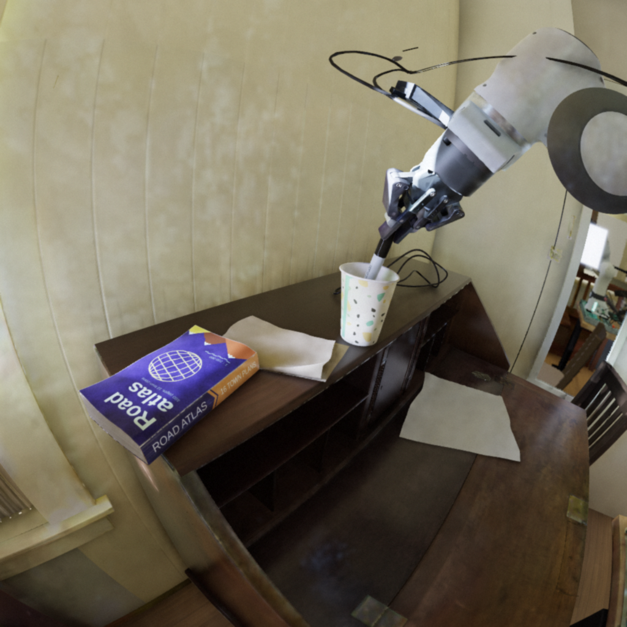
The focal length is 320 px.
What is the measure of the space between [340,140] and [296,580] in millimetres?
873

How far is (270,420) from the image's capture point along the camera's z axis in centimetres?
32.0

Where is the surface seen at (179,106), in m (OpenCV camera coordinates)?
(-0.203, -0.313, 0.376)

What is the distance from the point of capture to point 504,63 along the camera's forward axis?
0.199 meters

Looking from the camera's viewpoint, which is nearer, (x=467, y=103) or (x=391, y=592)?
(x=467, y=103)

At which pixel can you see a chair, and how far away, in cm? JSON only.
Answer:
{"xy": [593, 386], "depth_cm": 90.9}

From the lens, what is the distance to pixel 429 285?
2.564ft

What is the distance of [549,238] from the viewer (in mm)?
1053

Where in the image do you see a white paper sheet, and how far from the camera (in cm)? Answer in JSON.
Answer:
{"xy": [440, 409], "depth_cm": 73.0}

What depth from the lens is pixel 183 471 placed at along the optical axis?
0.794 ft

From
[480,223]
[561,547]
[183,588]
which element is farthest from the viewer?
[480,223]

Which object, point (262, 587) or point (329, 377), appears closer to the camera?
point (262, 587)

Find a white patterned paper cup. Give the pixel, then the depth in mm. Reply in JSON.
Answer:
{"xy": [367, 304], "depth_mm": 438}

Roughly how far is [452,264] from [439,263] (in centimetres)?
6.6

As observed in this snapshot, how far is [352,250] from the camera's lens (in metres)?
0.888

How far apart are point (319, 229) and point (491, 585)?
81.7 centimetres

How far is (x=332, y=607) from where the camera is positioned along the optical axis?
30.2cm

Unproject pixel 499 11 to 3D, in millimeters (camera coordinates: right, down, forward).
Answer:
(859, -1396, 781)

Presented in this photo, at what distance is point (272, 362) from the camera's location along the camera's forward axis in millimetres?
406

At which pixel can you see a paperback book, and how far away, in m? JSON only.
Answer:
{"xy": [152, 394], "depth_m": 0.281}

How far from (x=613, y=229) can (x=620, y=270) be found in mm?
172
